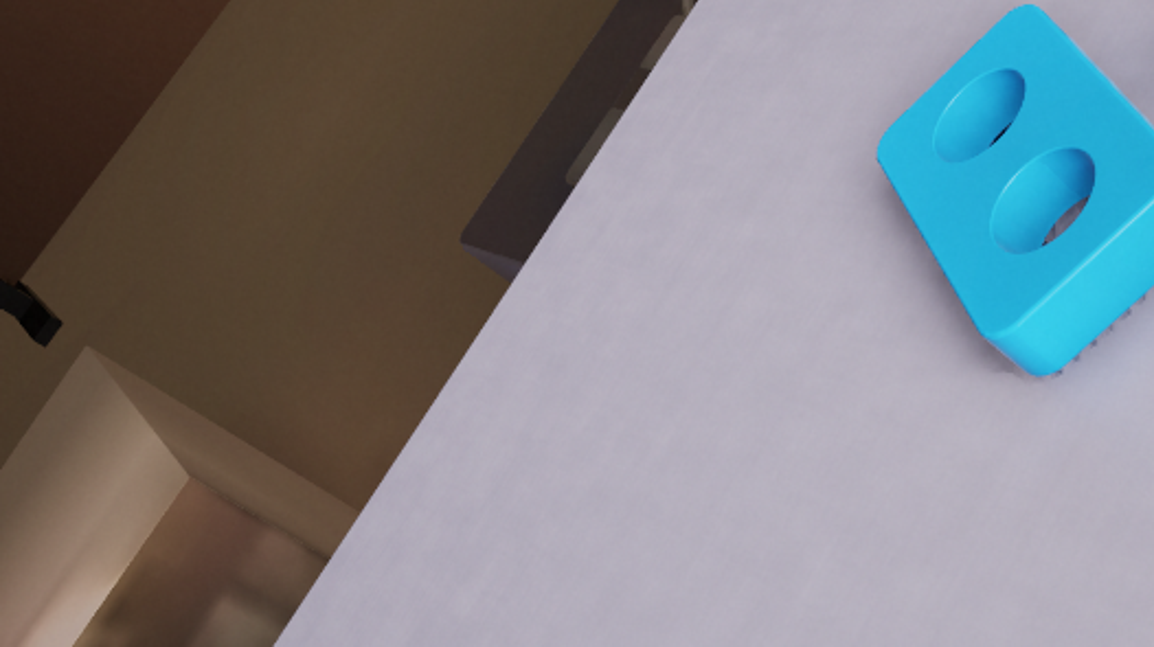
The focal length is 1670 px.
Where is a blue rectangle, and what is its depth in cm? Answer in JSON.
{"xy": [1069, 108], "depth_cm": 17.4}
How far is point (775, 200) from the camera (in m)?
0.226
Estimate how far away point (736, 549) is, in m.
0.185
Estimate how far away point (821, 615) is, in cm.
16.8
